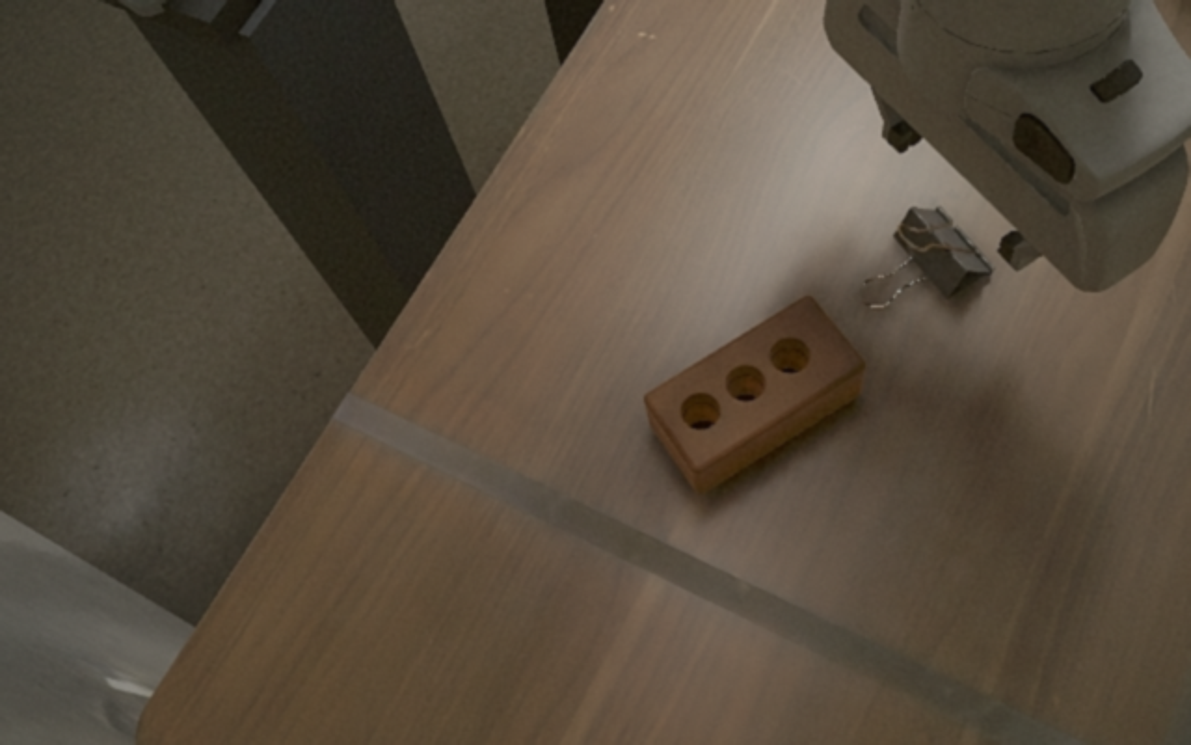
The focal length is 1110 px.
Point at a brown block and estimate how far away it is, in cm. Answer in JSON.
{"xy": [715, 388], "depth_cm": 59.1}
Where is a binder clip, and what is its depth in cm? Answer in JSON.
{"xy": [935, 235], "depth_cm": 62.6}
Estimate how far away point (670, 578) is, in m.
0.593
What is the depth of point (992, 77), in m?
0.435
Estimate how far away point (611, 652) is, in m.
0.582
